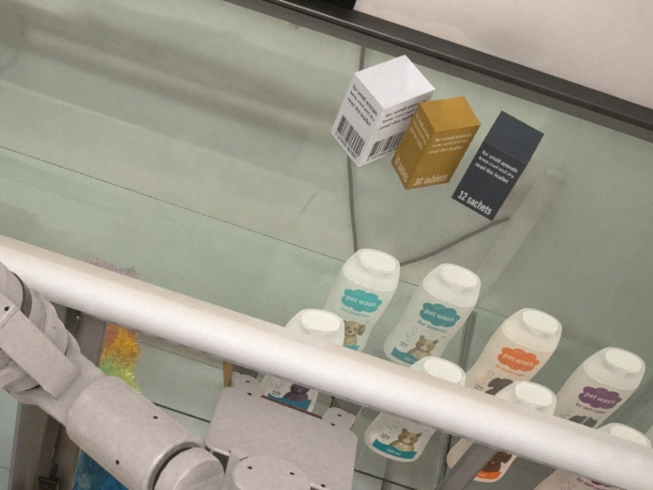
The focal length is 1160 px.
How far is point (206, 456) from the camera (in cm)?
101.9
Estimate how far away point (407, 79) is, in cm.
136.6
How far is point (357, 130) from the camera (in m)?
1.387
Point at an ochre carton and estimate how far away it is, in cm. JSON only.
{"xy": [445, 138], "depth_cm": 134.4}
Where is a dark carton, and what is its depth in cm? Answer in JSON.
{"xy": [499, 164], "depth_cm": 134.3}
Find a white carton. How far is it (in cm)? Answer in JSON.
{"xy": [371, 106], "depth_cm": 134.8}
